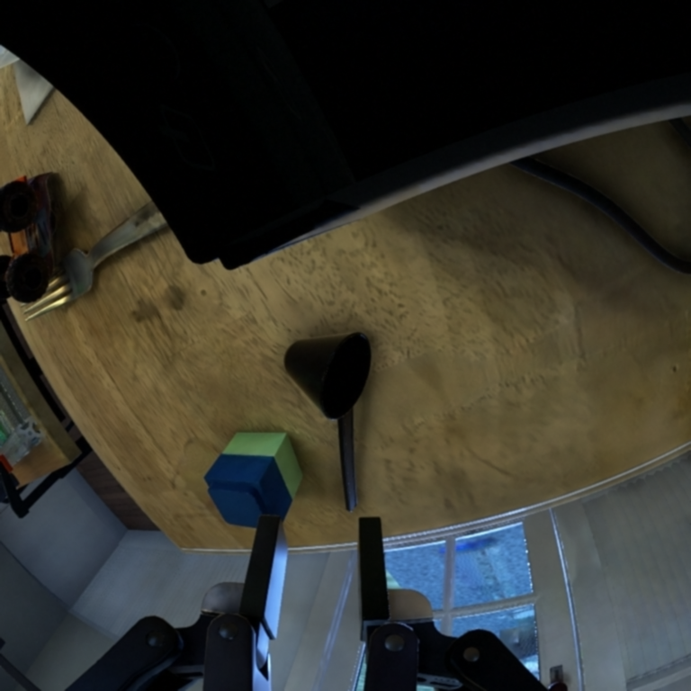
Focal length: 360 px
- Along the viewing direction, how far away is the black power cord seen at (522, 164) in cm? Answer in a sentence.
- It's roughly 10.3 centimetres from the lens.
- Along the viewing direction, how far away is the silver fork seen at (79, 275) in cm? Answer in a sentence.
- It's roughly 17.0 centimetres from the lens.
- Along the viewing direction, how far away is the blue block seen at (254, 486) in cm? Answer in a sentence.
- It's roughly 14.9 centimetres from the lens.
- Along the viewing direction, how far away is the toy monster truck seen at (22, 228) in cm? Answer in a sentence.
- It's roughly 12.5 centimetres from the lens.
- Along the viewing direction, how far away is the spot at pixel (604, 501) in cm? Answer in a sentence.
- It's roughly 96.5 centimetres from the lens.
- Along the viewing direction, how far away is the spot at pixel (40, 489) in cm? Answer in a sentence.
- It's roughly 43.4 centimetres from the lens.
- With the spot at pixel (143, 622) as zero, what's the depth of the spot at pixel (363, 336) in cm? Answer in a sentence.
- It's 7.9 centimetres farther away.
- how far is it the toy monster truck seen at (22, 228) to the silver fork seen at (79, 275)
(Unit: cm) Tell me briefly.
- About 5.0 centimetres apart.
